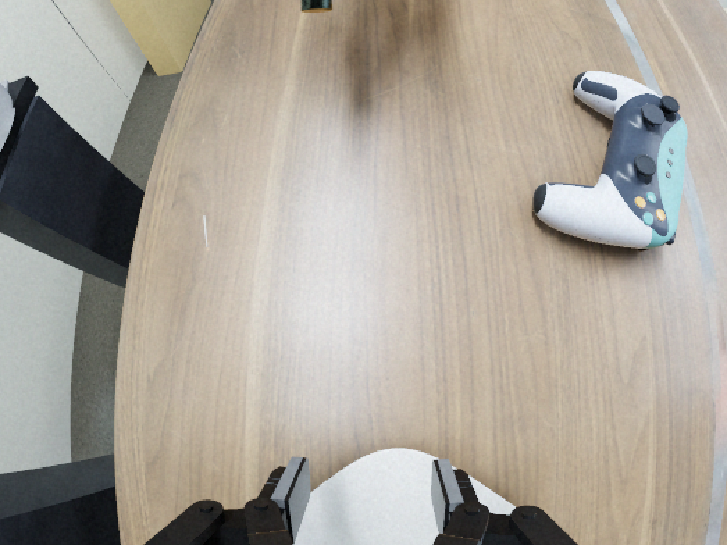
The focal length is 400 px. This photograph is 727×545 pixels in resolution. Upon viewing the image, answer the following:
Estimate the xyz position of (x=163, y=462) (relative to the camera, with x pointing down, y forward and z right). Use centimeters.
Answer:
(13.5, 23.3, -14.1)

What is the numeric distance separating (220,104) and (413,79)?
16.5 cm

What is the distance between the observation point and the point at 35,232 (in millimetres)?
411

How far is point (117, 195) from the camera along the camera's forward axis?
1.769 ft

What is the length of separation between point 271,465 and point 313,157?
216 millimetres

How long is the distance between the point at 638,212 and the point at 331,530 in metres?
0.277

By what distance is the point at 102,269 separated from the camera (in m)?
0.593

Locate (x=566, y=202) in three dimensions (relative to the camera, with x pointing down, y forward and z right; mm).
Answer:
(-44, 228, 130)

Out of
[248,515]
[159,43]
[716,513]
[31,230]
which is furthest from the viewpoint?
[159,43]

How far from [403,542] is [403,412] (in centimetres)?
8.7

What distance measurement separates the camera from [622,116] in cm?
23.5

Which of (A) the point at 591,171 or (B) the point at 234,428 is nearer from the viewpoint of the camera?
(B) the point at 234,428

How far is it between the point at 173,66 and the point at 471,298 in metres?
1.671

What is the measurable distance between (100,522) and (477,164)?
0.691 m

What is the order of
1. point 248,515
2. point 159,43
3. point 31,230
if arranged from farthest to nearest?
point 159,43 > point 31,230 > point 248,515

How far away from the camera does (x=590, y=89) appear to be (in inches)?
10.24

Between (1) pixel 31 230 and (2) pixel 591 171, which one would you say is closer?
(2) pixel 591 171

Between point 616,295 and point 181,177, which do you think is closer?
point 616,295

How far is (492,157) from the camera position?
0.275 meters

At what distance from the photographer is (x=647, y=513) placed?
0.200 meters

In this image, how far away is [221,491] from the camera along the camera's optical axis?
0.744 ft

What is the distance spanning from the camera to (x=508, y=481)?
0.219 meters

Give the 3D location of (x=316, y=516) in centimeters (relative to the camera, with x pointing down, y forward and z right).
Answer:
(14.7, 20.7, -3.0)
